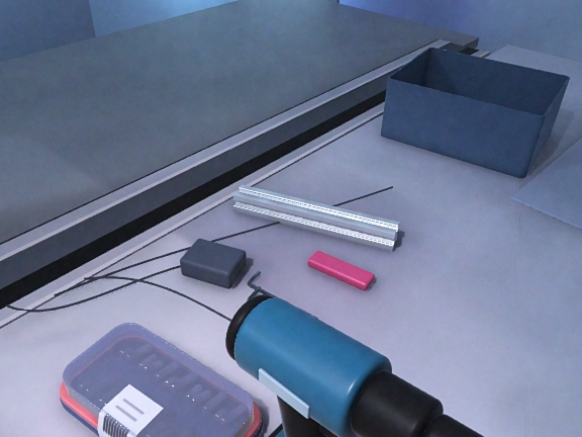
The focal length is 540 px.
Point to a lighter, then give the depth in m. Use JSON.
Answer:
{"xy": [324, 260], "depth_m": 0.685}

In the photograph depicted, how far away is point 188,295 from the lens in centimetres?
64.6

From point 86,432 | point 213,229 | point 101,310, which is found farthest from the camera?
point 213,229

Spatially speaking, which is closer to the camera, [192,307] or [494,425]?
[494,425]

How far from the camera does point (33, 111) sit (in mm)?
1038

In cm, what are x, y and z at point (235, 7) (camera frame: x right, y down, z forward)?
(-16.9, -64.4, 164.7)

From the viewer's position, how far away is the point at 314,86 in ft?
3.83

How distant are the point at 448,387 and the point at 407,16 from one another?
151.8 centimetres

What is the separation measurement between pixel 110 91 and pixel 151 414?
2.700 feet

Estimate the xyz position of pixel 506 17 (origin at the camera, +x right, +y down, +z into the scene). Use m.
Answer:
(0.632, -0.588, 1.587)

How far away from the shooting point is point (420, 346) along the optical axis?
1.944 ft

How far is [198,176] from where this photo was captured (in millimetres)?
862

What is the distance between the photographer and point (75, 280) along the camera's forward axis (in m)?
0.66

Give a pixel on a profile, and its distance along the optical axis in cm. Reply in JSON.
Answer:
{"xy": [287, 213], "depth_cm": 76.3}

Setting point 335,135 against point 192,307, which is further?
point 335,135

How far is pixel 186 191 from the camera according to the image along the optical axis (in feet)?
2.71

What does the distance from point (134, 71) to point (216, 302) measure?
0.77 m

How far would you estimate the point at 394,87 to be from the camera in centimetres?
92.4

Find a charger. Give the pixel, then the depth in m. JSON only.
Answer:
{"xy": [211, 261], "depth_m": 0.655}

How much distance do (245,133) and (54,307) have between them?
1.577 ft
